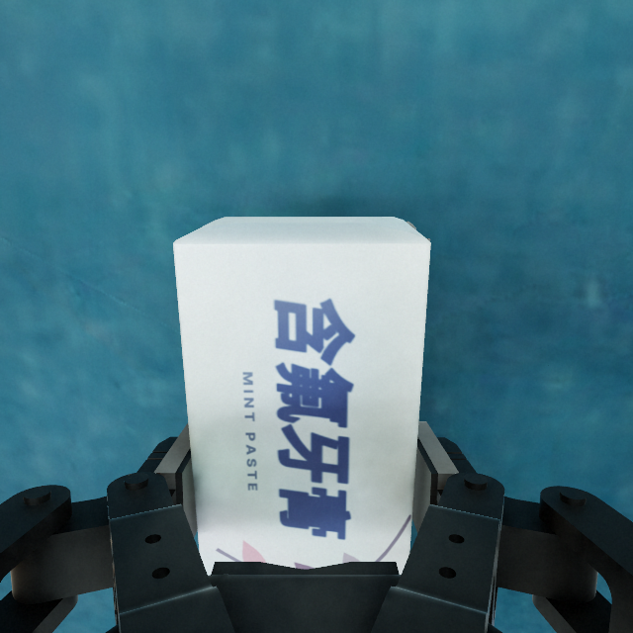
the point at <433, 562> distance from lens: 7.4 cm.
farther target (the point at <198, 463>, the point at <285, 51>): The point at <285, 51>.
d_depth(the point at <558, 204>, the point at <197, 554>): 11.8 cm.
